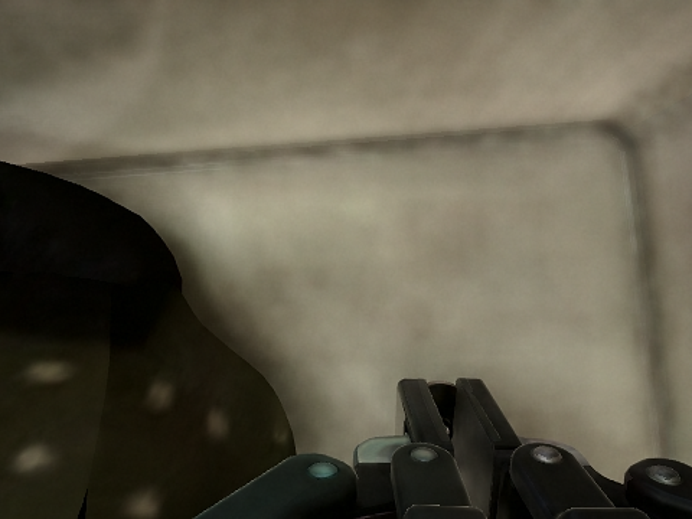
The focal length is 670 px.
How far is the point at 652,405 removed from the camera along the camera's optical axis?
214 millimetres

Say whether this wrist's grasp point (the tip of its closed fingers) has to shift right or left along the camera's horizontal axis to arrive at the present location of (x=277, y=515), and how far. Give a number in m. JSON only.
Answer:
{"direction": "left", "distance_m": 0.033}

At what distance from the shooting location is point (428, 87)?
0.560 feet

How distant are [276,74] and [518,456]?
0.310 feet

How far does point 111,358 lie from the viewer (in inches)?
5.63

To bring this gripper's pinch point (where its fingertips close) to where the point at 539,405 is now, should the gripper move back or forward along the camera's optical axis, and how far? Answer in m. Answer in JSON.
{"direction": "forward", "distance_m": 0.043}

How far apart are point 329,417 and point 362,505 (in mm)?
89

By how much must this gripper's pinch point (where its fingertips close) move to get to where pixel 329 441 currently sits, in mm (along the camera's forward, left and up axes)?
(35, 28, -16)

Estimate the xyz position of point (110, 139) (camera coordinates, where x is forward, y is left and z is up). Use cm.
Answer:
(18.0, 6.4, 3.3)

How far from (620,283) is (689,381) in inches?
1.36

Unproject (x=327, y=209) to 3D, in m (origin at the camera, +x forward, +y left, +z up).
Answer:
(0.206, 0.006, 0.015)

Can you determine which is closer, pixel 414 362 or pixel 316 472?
pixel 316 472

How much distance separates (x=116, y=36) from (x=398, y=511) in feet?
0.32

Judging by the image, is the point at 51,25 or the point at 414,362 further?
the point at 414,362

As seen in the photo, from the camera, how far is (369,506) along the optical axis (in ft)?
0.37

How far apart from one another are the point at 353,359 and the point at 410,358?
1.7cm

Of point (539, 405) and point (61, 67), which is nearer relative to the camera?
point (61, 67)

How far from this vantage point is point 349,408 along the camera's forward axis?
0.20 meters

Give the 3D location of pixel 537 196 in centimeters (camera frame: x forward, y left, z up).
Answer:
(21.4, -6.0, 2.0)

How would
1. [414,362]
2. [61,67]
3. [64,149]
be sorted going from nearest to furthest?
[61,67]
[64,149]
[414,362]

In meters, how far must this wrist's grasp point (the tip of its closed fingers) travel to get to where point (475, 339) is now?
0.05

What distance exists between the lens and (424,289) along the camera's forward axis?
0.21 metres

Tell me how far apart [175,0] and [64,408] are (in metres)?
0.08

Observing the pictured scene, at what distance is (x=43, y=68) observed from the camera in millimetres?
134

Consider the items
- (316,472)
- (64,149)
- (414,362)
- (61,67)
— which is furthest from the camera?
(414,362)

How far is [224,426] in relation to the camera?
0.15m

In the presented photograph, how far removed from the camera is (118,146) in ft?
0.61
